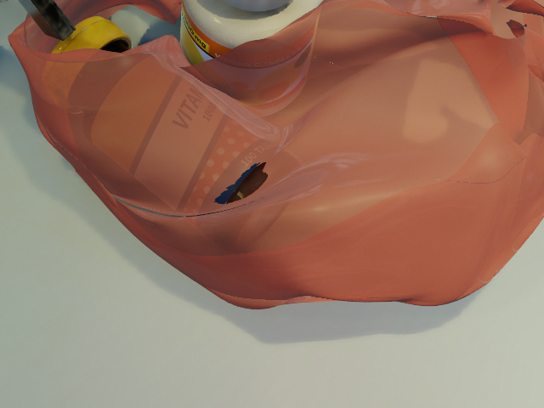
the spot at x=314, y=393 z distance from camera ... 67 centimeters
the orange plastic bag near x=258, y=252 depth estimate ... 63 centimeters
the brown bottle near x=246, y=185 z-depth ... 64 centimeters
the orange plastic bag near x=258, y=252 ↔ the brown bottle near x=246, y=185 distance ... 3 centimeters
